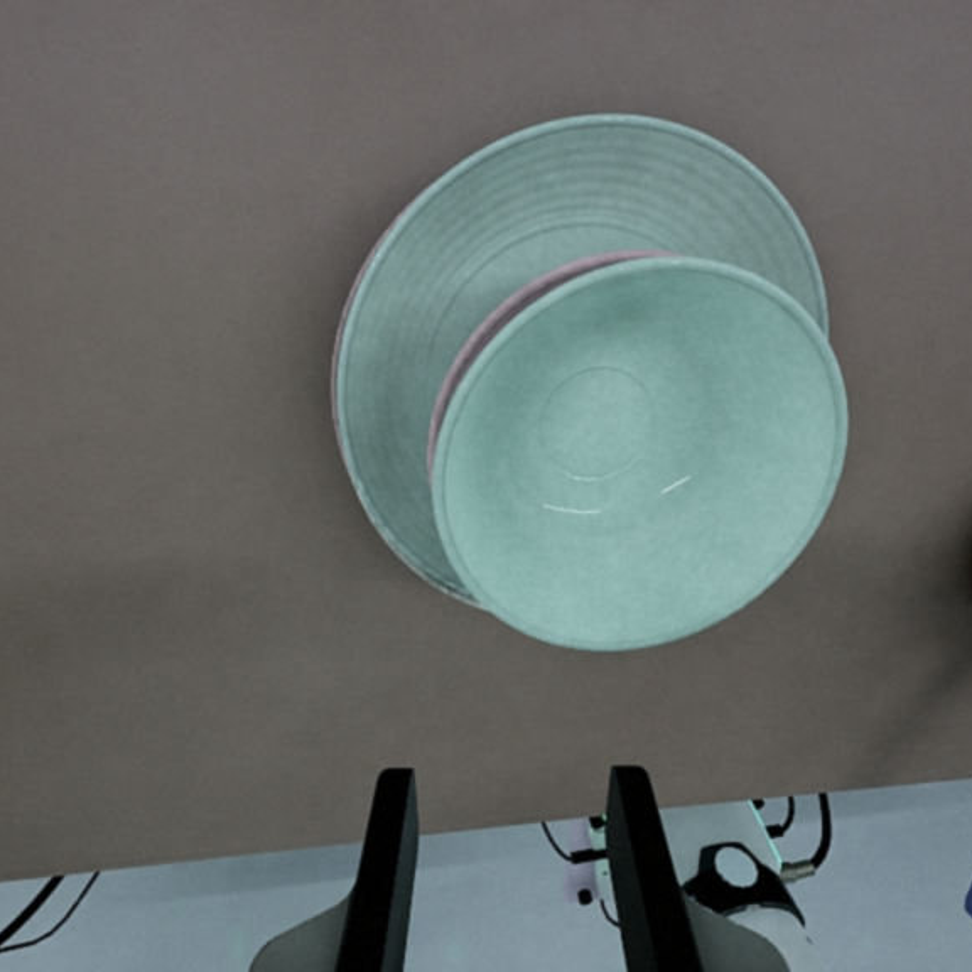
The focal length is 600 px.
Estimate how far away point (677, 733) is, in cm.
41.2
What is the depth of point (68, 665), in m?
0.32
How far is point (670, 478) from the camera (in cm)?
24.8
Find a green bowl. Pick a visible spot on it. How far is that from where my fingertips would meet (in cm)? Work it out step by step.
Where the fingertips would meet: pixel (512, 795), depth: about 11.7 cm
Green bowl: pixel (699, 486), depth: about 24.3 cm
Ahead = object depth - fingertip depth = 24.3 - 11.7 = 12.6 cm
Right of the fingertips: about 7.9 cm
Down from the fingertips: about -6.0 cm
Straight-line distance = sqrt(ahead^2 + right^2 + down^2) = sqrt(12.6^2 + 7.9^2 + (-6.0)^2) = 16.0 cm
